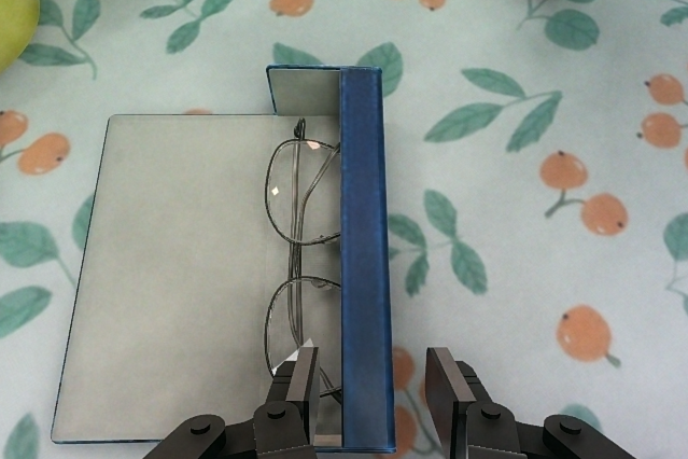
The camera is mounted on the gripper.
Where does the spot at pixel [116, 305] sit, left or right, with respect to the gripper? left
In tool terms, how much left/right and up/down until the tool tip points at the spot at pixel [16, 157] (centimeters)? left: 17.8; up: 7.6
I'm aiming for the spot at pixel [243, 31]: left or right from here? left
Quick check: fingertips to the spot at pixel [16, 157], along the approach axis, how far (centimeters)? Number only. 8.3
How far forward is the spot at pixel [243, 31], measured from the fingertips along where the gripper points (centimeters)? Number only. 12.8
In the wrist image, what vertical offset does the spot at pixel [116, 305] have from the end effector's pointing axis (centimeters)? up: 1.1
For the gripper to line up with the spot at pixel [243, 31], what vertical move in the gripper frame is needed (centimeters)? up: 14.5
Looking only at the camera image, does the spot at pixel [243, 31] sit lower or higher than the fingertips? higher
